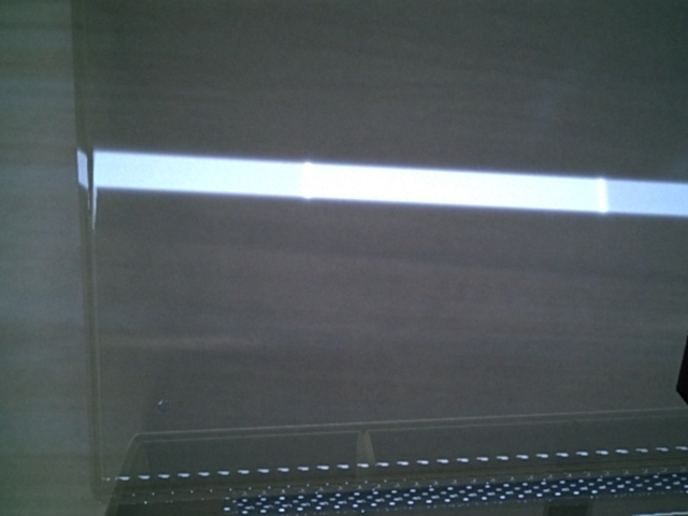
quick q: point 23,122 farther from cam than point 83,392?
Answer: no
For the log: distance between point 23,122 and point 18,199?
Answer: about 0.019 m
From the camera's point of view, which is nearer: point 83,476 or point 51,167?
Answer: point 51,167
